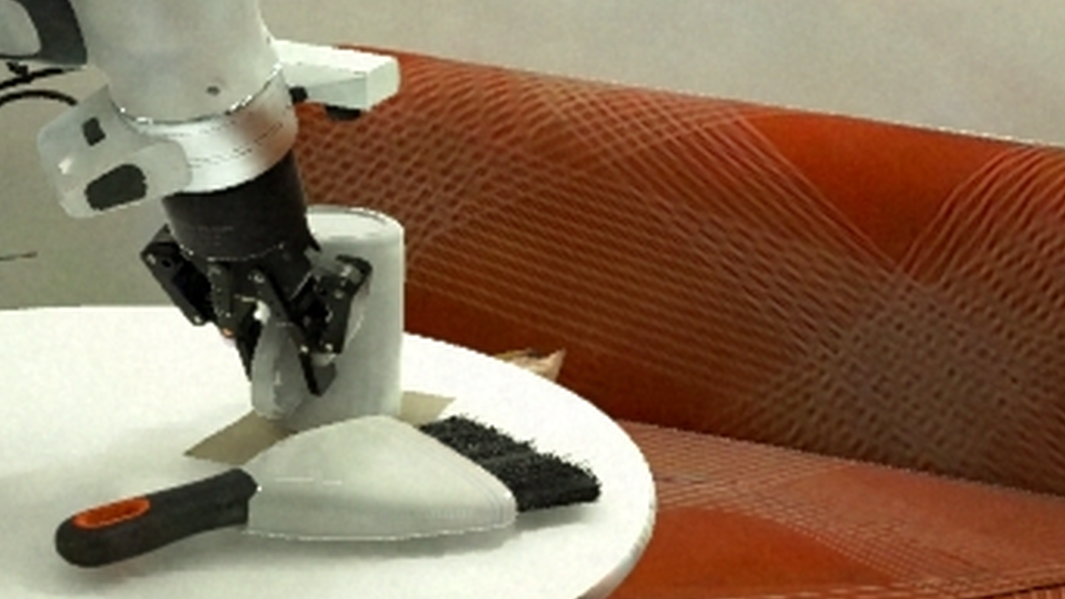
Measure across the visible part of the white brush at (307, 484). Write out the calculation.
Physical size: about 25.2 cm
Edges: (109, 503), (561, 460)
Size in the image = sqrt((561 - 109)^2 + (503 - 460)^2) = 454 px
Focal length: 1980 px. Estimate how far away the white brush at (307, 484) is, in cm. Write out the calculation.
Depth = focal length * physical size / size in the image = 1980 * 25.2 / 454 = 109.9 cm
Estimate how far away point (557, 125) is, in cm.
207.5
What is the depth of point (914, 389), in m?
2.05
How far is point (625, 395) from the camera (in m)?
2.12
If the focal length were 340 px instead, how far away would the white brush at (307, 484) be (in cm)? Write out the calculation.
Depth = focal length * physical size / size in the image = 340 * 25.2 / 454 = 18.9 cm
